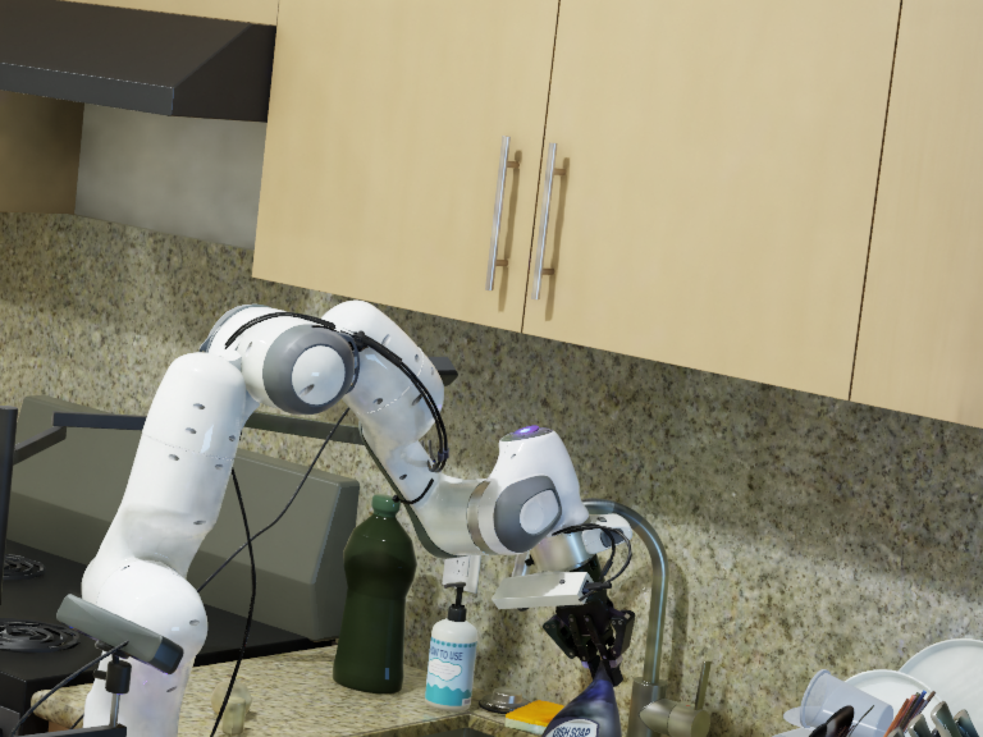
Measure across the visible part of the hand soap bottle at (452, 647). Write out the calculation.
Real size ≈ 18.8 cm
Endpoints: (446, 711), (460, 580)
Size in pixels = √((460 - 446)² + (711 - 580)²) = 132 px
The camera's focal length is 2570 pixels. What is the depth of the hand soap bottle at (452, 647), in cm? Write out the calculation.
Depth = focal length · real size / size in pixels = 2570 · 18.8 / 132 = 366.0 cm
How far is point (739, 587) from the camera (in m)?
3.557
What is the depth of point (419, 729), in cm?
363.5
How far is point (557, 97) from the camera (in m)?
3.367
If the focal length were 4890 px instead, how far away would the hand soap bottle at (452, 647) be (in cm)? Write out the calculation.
Depth = focal length · real size / size in pixels = 4890 · 18.8 / 132 = 696.5 cm
